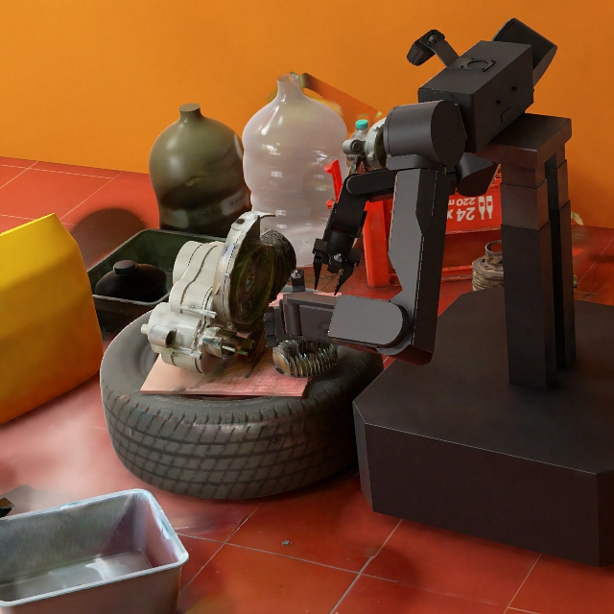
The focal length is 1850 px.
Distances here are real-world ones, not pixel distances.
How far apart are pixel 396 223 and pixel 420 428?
0.473 meters

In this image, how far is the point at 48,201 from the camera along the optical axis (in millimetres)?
5270

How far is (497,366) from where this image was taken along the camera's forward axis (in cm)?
371.6

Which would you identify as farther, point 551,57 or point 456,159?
point 551,57

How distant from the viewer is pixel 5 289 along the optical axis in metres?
4.087

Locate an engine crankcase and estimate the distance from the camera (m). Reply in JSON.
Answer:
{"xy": [213, 306], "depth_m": 3.758}

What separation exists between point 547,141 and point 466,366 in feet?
1.808

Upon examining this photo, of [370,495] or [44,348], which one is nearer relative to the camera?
[370,495]

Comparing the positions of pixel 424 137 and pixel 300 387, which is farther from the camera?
pixel 300 387

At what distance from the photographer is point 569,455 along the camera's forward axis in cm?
340.6

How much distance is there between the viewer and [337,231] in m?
3.869

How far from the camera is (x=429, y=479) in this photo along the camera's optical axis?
355.9 centimetres

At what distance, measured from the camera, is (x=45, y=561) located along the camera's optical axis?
3.620 metres

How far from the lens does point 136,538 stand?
3.677 meters

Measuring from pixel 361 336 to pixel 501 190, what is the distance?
0.443 meters

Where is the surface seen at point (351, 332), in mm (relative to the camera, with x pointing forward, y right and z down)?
(3244, 78, 45)

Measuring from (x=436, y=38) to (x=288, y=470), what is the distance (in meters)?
0.933

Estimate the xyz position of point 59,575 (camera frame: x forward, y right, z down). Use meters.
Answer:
(3.614, -0.483, 0.525)
